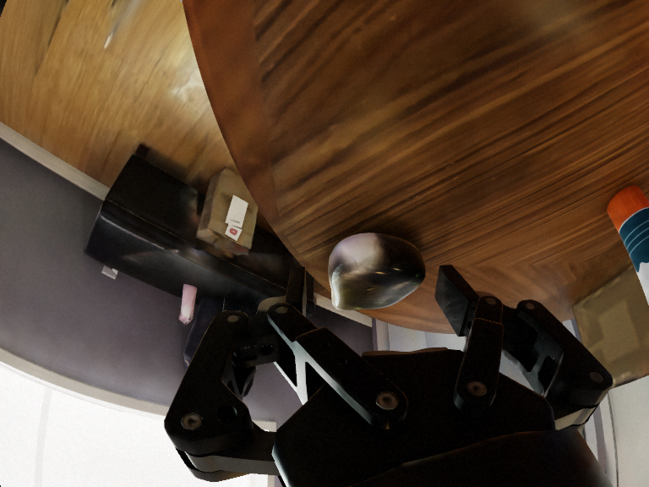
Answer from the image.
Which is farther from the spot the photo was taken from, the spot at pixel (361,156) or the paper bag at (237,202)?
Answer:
The paper bag at (237,202)
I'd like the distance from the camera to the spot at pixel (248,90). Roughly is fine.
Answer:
About 9 centimetres
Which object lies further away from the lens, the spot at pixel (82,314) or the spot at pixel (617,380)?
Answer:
The spot at pixel (82,314)
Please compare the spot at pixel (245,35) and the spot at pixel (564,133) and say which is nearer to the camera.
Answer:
The spot at pixel (245,35)
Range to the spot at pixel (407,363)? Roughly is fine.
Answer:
About 9 centimetres
